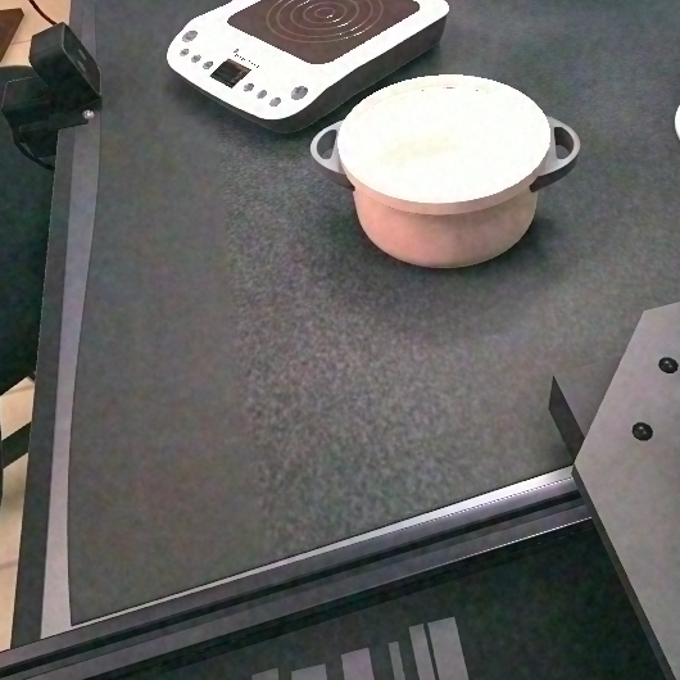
From the image, the width of the round container is estimated at 124 mm.
From the camera's viewpoint, the closer of the white induction cooker at column 306, row 34 and the round container is the round container.
